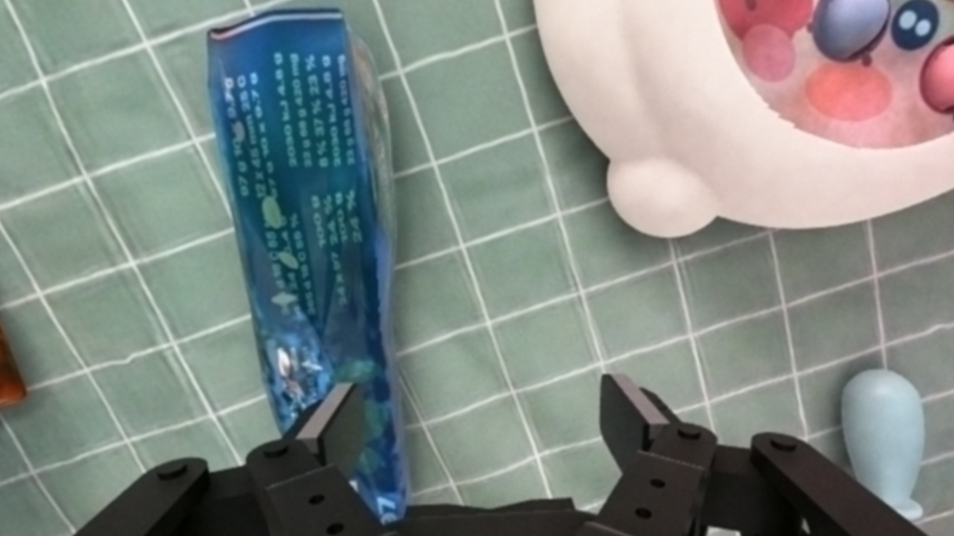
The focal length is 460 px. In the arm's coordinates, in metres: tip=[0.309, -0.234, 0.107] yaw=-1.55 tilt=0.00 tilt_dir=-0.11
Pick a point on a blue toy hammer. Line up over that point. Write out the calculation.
Blue toy hammer: at (882, 401)
Spot straight below the gripper: (480, 338)
Offset right in the picture ≈ 0.187 m
Offset up in the picture ≈ -0.030 m
Picture right, in the arm's axes = (cos(yaw), sin(yaw)) = (cos(-1.55), sin(-1.55)) = (0.021, -1.000)
Picture up, in the arm's axes = (-sin(yaw), cos(yaw)) = (1.000, 0.021)
Move = offset right × picture right + offset up × picture up = 0.187 × (0.021, -1.000) + (-0.030) × (1.000, 0.021) = (-0.026, -0.188) m
Goal = tip + move = (0.309, -0.234) + (-0.026, -0.188) = (0.283, -0.422) m
Length of the move = √((-0.026)² + (-0.188)²) = 0.190 m
Lined up before moving (within 0.02 m)? 0.190 ≥ 0.02, so no
